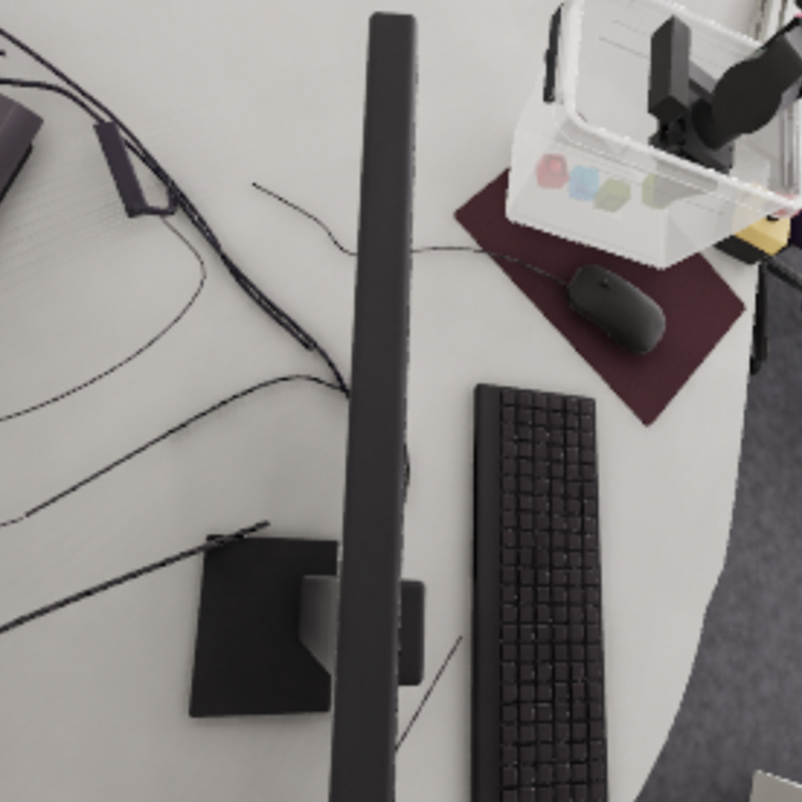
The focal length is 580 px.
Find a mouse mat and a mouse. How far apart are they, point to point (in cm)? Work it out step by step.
Mouse mat: at (646, 396), depth ≈ 71.1 cm
Mouse: at (600, 286), depth ≈ 68.4 cm
Gap in the image plane ≈ 14.4 cm
Depth gap = 71.1 - 68.4 = 2.7 cm
Straight-line distance = √(gap in the image plane² + depth gap²) = √(14.4² + 2.7²) = 14.7 cm
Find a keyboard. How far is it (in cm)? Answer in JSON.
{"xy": [541, 448], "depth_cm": 63.5}
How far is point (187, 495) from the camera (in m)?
0.543
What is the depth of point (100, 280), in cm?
55.5
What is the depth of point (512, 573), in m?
0.599
